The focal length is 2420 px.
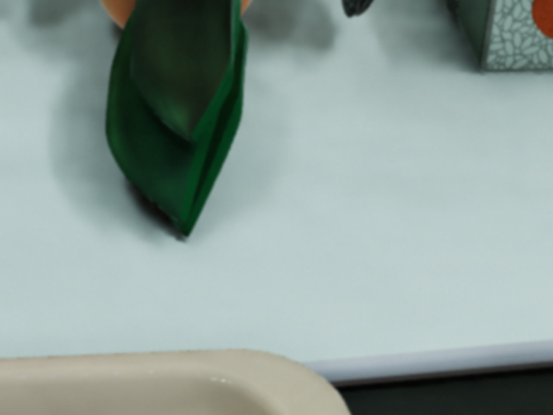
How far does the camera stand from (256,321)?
443 millimetres

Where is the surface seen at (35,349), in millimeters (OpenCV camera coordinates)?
(-43, 25, 432)

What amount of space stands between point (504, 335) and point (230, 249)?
0.055 m

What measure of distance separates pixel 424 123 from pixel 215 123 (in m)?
0.063

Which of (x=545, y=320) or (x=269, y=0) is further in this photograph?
(x=269, y=0)

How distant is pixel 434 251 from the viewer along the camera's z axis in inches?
18.31

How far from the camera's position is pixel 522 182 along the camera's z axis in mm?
486

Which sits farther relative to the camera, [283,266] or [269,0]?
[269,0]

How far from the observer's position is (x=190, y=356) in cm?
42.3

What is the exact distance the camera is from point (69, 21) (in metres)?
0.521

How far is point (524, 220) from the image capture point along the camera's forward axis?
476 mm

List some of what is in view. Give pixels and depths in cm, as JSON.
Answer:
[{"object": "orange toy carrot", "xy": [175, 82], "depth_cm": 45.2}]

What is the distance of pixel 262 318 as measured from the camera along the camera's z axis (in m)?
0.444

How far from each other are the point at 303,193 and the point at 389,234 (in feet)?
0.066

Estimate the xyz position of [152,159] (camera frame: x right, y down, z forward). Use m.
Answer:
(-0.023, -0.009, 0.457)

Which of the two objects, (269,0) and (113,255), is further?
(269,0)

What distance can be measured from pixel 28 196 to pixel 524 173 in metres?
0.100

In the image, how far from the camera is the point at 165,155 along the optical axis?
0.456m
